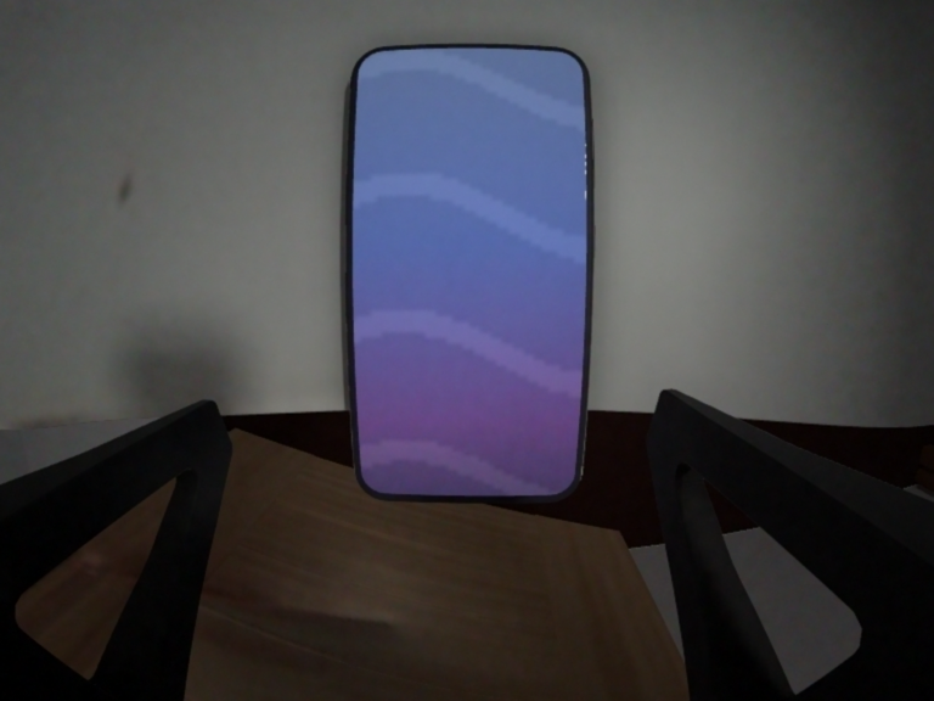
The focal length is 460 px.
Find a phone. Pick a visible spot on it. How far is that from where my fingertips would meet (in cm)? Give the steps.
Where the fingertips would meet: pixel (430, 424), depth ≈ 8.8 cm
Phone: pixel (495, 172), depth ≈ 11.9 cm
Forward = object depth − fingertip depth = 11.9 − 8.8 = 3.1 cm
Right of the fingertips ≈ 1.5 cm
Down from the fingertips ≈ -6.2 cm
Total distance = √(forward² + right² + down²) = √(3.1² + 1.5² + (-6.2)²) = 7.1 cm
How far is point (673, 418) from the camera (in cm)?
7.7
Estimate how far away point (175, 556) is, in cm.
6.7
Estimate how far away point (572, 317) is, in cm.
12.5
